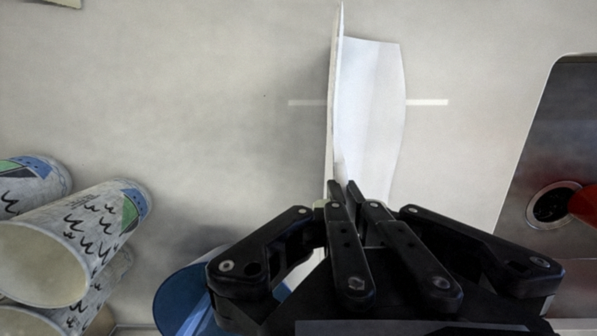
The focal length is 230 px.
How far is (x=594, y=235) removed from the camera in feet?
1.66

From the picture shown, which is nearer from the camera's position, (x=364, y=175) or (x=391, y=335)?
(x=391, y=335)

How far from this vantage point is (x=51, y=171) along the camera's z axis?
25.6 centimetres

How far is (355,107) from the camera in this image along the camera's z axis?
0.24 meters

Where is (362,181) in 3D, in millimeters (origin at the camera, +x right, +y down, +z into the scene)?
(77, 16, 275)

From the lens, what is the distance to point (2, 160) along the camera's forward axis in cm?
23.3

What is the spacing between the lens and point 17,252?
0.20 m

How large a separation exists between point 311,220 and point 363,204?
0.103 feet

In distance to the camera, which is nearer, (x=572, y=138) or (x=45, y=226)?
(x=45, y=226)

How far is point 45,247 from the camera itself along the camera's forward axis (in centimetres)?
22.4

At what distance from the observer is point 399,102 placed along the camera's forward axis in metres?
0.24

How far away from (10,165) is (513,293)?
0.39 meters

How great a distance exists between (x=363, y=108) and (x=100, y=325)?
0.48 meters

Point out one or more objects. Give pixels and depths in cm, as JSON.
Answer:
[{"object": "white napkin", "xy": [379, 77], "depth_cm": 23.4}, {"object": "paper cup", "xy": [42, 273], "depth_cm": 21.4}]

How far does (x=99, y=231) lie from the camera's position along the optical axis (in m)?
0.20

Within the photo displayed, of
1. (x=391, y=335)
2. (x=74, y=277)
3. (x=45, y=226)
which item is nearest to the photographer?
(x=391, y=335)

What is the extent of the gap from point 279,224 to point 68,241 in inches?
7.33

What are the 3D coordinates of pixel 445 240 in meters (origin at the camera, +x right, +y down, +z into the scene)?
(0.072, 0.035, 0.112)
